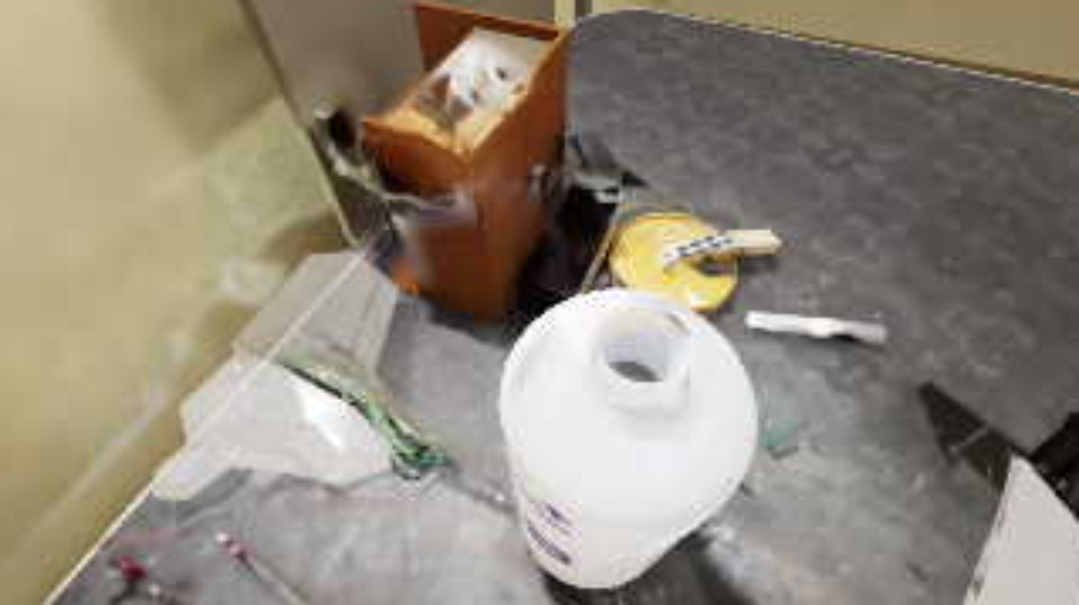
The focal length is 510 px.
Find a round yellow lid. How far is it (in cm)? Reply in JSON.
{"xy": [654, 231], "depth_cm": 43.8}
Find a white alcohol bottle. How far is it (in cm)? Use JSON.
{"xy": [613, 383], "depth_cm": 14.6}
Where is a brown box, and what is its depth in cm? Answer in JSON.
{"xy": [481, 228], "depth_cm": 31.4}
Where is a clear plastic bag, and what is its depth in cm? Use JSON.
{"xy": [323, 339], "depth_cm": 33.7}
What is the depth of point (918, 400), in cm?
35.8
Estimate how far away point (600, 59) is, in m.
0.648
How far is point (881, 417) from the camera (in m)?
0.351
